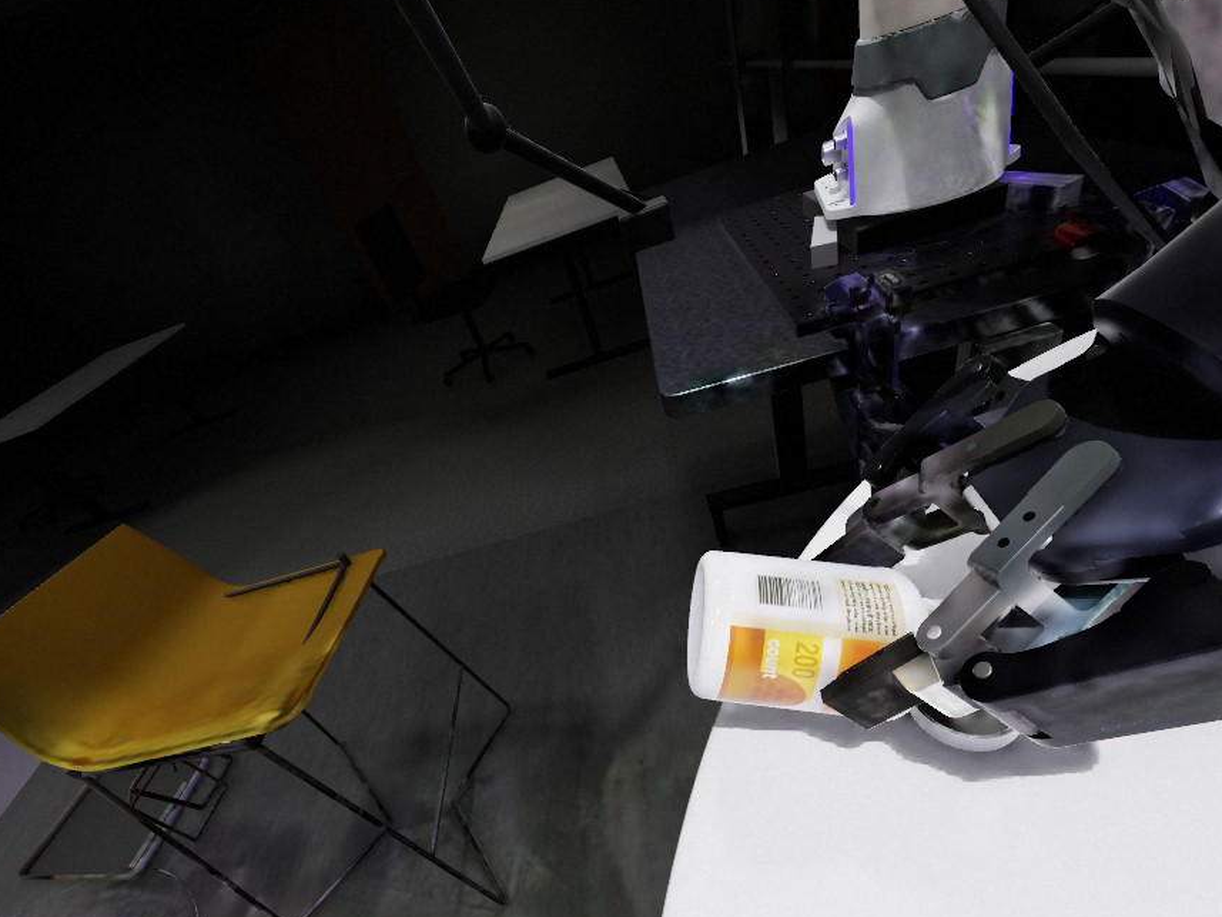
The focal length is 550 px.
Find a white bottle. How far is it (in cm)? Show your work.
Pixel: (834, 611)
Edges: (805, 711), (820, 562)
Size in the image = sqrt((820 - 805)^2 + (711 - 562)^2) = 150 px
True size ≈ 5.3 cm
Depth = focal length * true size / size in the image = 550 * 5.3 / 150 = 19.4 cm
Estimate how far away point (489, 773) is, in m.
1.44
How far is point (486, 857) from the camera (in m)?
1.28
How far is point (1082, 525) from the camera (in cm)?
13.9
